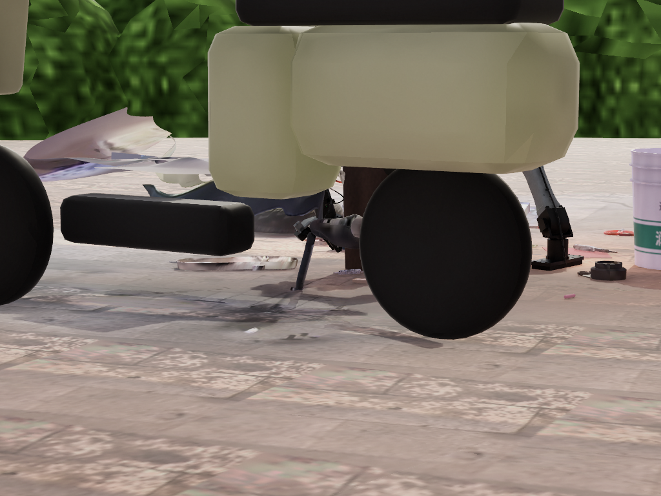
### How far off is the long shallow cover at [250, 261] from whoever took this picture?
4.44 m

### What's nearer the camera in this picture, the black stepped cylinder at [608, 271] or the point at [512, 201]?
The point at [512, 201]

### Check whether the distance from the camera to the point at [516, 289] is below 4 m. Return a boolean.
True

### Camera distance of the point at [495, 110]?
3.01 m

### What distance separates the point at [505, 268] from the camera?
3.16 m

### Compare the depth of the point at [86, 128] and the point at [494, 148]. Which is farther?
The point at [86, 128]

